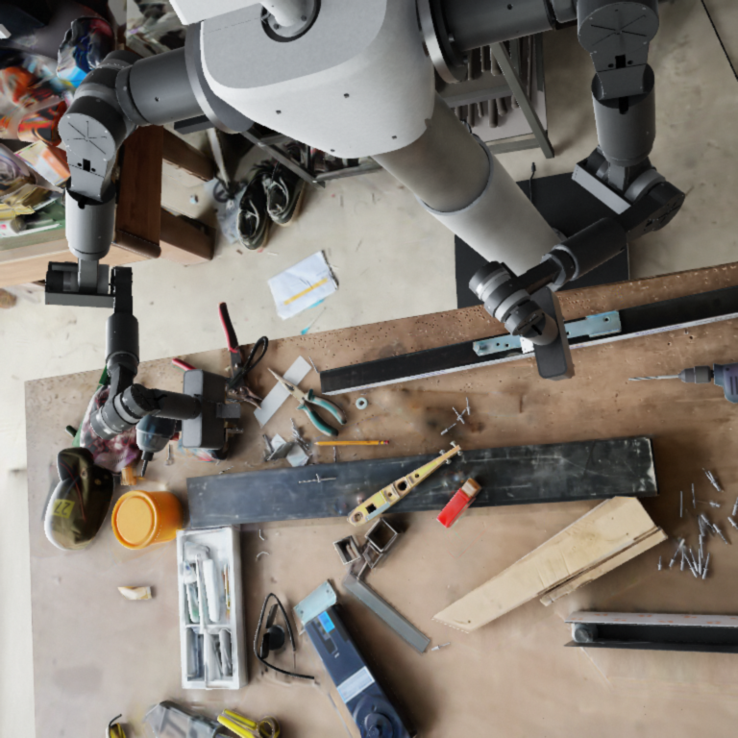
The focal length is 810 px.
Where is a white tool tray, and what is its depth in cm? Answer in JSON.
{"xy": [226, 545], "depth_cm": 172.1}
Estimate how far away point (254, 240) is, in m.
2.788
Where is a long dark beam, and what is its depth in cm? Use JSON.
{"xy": [590, 476], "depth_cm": 140.0}
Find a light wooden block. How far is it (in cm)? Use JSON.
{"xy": [576, 552], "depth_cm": 138.5}
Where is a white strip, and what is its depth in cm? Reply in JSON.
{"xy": [273, 403], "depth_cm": 173.1}
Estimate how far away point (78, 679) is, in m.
1.869
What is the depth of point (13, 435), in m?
3.237
